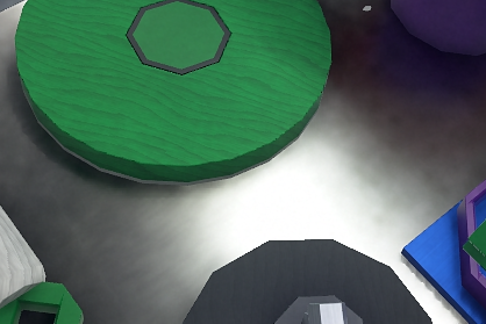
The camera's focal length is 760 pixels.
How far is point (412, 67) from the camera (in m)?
0.38
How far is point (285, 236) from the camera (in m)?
0.31
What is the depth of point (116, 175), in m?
0.32
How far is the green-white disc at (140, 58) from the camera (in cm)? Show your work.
True size ≈ 13.7 cm
Edges: (16, 58), (331, 58)
Size in the image = 331 - 16 = 315 px
Depth = focal length × true size / size in the image = 760 × 13.7 / 315 = 33.1 cm
